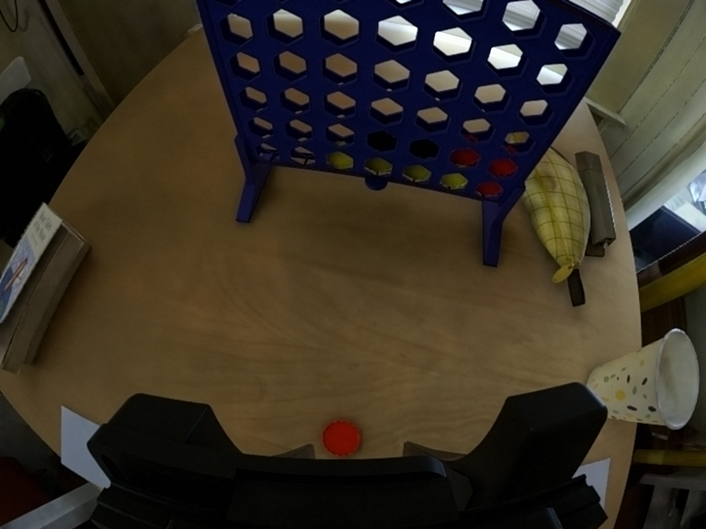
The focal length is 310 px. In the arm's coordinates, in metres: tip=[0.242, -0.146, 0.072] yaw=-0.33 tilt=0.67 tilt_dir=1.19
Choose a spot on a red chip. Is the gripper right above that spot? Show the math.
Red chip: pixel (343, 443)
Spot straight below the gripper: (353, 426)
Offset right in the picture ≈ -0.008 m
Offset up in the picture ≈ -0.016 m
Picture right, in the arm's axes = (cos(yaw), sin(yaw)) = (cos(-0.33), sin(-0.33)) = (0.946, -0.324)
Picture up, in the arm's axes = (-sin(yaw), cos(yaw)) = (0.324, 0.946)
Move = offset right · picture right + offset up · picture up = -0.008 · (0.946, -0.324) + (-0.016) · (0.324, 0.946) = (-0.013, -0.013) m
Goal = tip + move = (0.242, -0.146) + (-0.013, -0.013) = (0.229, -0.159) m
Distance to move = √((-0.013)² + (-0.013)²) = 0.018 m
Lined up (within 0.02 m)? 0.018 < 0.02, so yes
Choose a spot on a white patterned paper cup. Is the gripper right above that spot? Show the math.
White patterned paper cup: pixel (647, 394)
Spot straight below the gripper: (353, 426)
Offset right in the picture ≈ 0.238 m
Offset up in the picture ≈ -0.009 m (measured in the arm's xy plane; from this camera angle, the point appears above the landing spot)
Picture right, in the arm's axes = (cos(yaw), sin(yaw)) = (cos(-0.33), sin(-0.33)) = (0.946, -0.324)
Picture up, in the arm's axes = (-sin(yaw), cos(yaw)) = (0.324, 0.946)
Move = offset right · picture right + offset up · picture up = 0.238 · (0.946, -0.324) + (-0.009) · (0.324, 0.946) = (0.222, -0.086) m
Goal = tip + move = (0.242, -0.146) + (0.222, -0.086) = (0.464, -0.232) m
Distance to move = √(0.222² + (-0.086)²) = 0.238 m
Lined up (within 0.02 m)? 0.238 ≥ 0.02, so no
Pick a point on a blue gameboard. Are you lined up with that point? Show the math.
Blue gameboard: pixel (563, 93)
Spot straight below the gripper: (353, 426)
Offset right in the picture ≈ 0.138 m
Offset up in the picture ≈ 0.192 m
Picture right, in the arm's axes = (cos(yaw), sin(yaw)) = (cos(-0.33), sin(-0.33)) = (0.946, -0.324)
Picture up, in the arm's axes = (-sin(yaw), cos(yaw)) = (0.324, 0.946)
Move = offset right · picture right + offset up · picture up = 0.138 · (0.946, -0.324) + 0.192 · (0.324, 0.946) = (0.193, 0.137) m
Goal = tip + move = (0.242, -0.146) + (0.193, 0.137) = (0.435, -0.009) m
Distance to move = √(0.193² + 0.137²) = 0.237 m
Lined up (within 0.02 m)? 0.237 ≥ 0.02, so no
